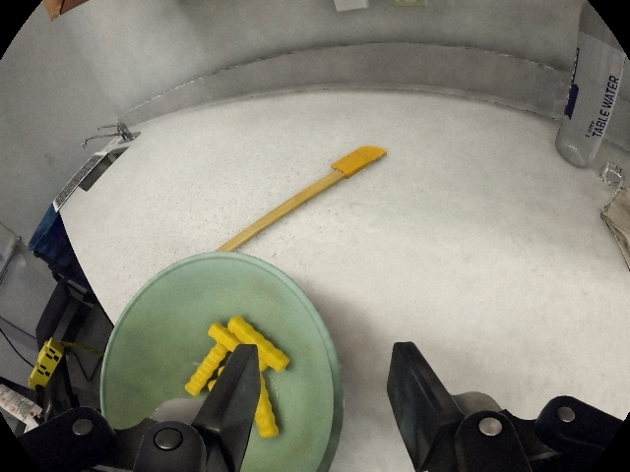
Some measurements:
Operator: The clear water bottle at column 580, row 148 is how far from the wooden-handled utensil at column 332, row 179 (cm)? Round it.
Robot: Best guess: 36 cm.
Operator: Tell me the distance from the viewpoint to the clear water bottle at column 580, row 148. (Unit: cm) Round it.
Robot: Close to 18 cm.
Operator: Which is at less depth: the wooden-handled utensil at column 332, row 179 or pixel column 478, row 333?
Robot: Pixel column 478, row 333, by the look of it.
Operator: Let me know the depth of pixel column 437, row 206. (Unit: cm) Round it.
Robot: I'd say 23 cm.
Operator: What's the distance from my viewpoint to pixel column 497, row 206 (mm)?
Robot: That's 214 mm.
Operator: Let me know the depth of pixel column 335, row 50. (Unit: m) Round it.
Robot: Around 0.42 m.
